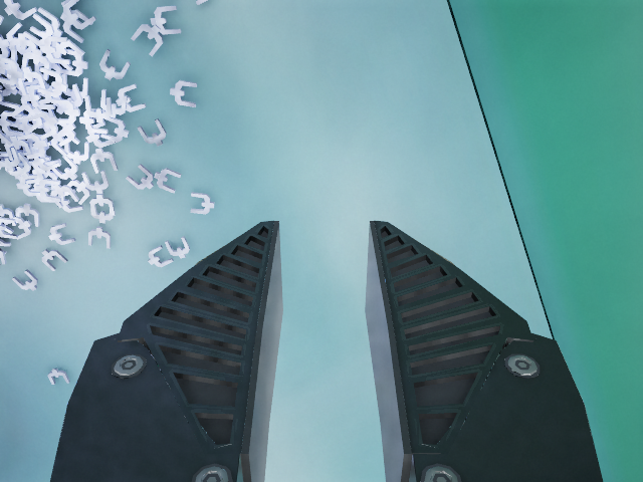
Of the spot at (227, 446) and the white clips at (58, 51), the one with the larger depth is the white clips at (58, 51).
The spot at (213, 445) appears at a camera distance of 8.0 cm.
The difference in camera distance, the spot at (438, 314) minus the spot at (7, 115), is -4.9 cm.
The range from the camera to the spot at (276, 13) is 14.4 cm.
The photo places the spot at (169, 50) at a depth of 14.8 cm.
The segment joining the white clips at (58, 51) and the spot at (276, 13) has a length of 5.7 cm.
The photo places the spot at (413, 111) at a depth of 15.7 cm.
